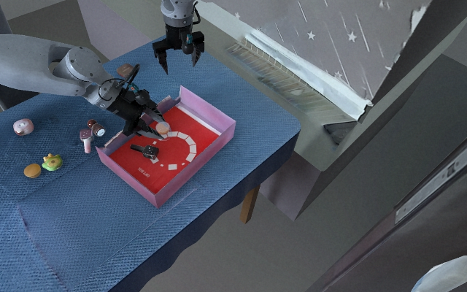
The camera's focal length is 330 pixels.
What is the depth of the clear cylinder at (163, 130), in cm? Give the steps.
Physical size ~ 5.0 cm
Edge pixels: (161, 121), (166, 140)
Size in pixels = sqrt((166 - 161)**2 + (140 - 121)**2) = 20 px
Depth = focal length * physical size / size in pixels = 330 * 5.0 / 20 = 82.5 cm
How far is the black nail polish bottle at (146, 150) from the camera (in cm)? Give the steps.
Physical size ~ 8.2 cm
Edge pixels: (130, 145), (157, 154)
Size in pixels = sqrt((157 - 130)**2 + (154 - 145)**2) = 28 px
Depth = focal length * physical size / size in pixels = 330 * 8.2 / 28 = 96.6 cm
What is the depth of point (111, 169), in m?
0.90
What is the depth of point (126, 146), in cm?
94.6
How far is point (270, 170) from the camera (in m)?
1.07
